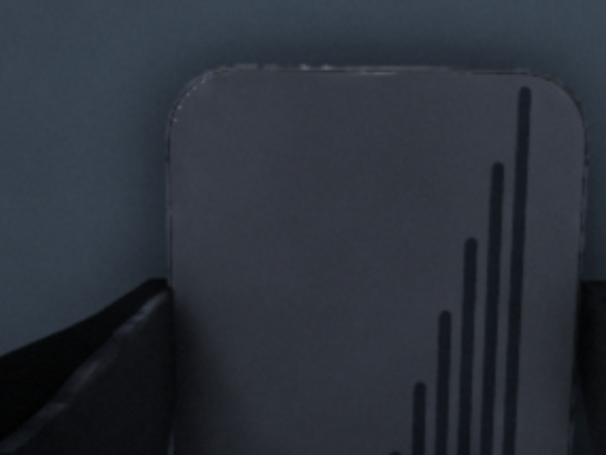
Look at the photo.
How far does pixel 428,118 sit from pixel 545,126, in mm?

20

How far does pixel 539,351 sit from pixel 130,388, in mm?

70

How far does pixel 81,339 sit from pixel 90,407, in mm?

16

